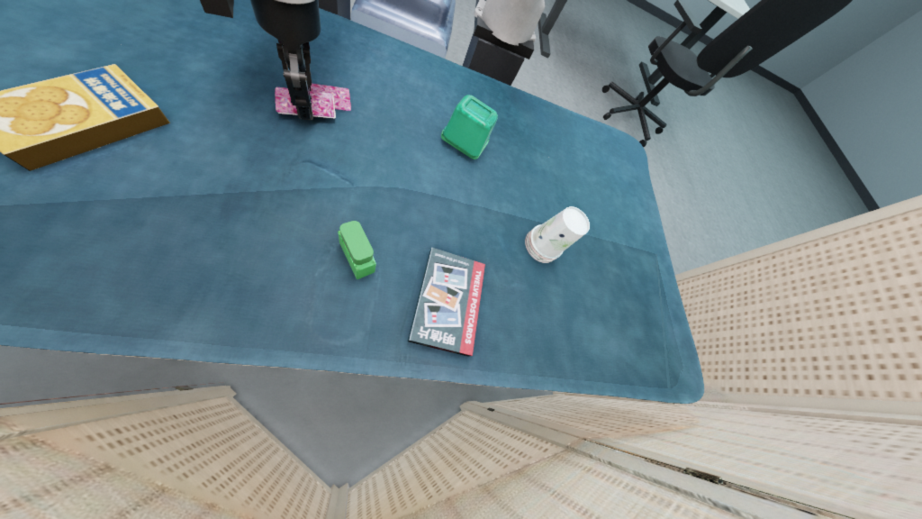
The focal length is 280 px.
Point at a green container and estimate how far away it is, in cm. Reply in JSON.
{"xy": [477, 127], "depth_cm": 51.8}
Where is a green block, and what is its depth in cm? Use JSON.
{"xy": [360, 263], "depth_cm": 37.5}
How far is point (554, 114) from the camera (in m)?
0.727
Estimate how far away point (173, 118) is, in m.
0.408
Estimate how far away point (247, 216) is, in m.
0.390
